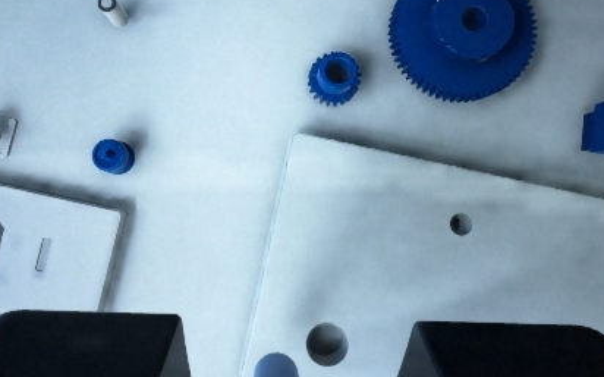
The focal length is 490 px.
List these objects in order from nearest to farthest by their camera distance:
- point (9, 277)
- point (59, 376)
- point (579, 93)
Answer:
point (59, 376), point (9, 277), point (579, 93)

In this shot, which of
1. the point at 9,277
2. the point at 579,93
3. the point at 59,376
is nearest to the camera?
the point at 59,376

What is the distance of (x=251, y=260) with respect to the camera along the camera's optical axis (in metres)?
0.21

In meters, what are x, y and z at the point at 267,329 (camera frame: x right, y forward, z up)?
(-0.014, 0.201, -0.056)

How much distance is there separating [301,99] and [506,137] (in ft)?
0.30

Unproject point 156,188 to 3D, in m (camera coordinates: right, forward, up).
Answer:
(-0.065, 0.213, 0.000)

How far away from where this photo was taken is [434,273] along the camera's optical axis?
206 mm

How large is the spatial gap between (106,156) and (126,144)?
0.02 metres

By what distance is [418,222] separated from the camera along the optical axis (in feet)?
0.68

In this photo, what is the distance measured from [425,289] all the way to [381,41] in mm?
109

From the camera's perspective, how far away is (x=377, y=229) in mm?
205

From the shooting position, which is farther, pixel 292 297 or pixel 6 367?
pixel 292 297

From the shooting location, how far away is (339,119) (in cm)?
21.9

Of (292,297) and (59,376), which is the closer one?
(59,376)

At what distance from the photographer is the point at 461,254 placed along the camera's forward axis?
207 mm

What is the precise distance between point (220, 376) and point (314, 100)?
0.13 m

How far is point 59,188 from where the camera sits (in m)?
0.21

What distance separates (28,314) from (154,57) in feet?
0.61

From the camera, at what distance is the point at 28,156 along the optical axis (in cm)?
21.0

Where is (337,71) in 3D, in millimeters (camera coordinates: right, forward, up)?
(16, 217, 53)

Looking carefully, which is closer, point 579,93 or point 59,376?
point 59,376

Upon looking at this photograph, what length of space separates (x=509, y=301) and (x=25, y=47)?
0.772 ft

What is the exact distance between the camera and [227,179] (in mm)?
215
